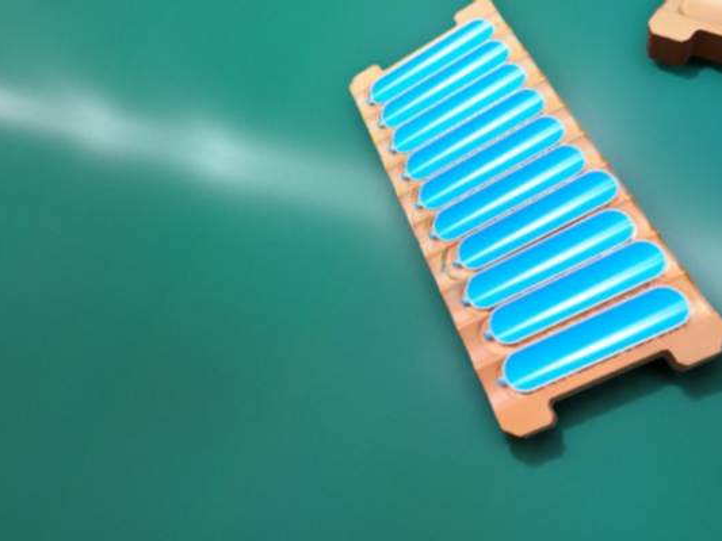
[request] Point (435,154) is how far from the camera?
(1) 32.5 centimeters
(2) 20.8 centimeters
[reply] (2) 20.8 centimeters
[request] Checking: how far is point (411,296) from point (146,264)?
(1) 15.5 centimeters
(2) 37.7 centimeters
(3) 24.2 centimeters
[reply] (1) 15.5 centimeters
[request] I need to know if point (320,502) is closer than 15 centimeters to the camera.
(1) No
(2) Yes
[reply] (1) No
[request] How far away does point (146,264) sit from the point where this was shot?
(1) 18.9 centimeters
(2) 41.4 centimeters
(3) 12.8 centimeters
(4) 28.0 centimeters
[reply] (4) 28.0 centimeters
